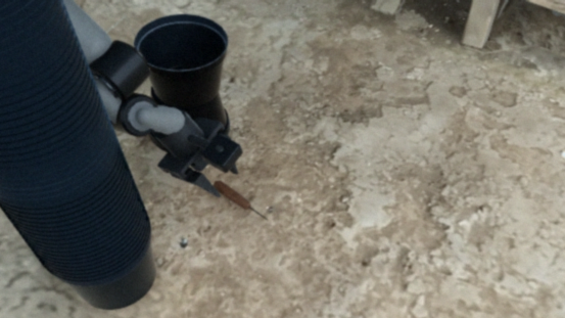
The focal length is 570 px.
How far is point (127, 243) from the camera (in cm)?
70.0
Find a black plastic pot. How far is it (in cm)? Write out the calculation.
Position in the image: (194, 42)
Edges: (180, 14), (180, 107)
Apparent size = 107 − 14 = 93 px
Actual size ≈ 15.8 cm
Distance = focal length × actual size / apparent size = 570 × 15.8 / 93 = 96.8 cm
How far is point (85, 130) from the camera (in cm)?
55.8
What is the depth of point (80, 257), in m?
0.665
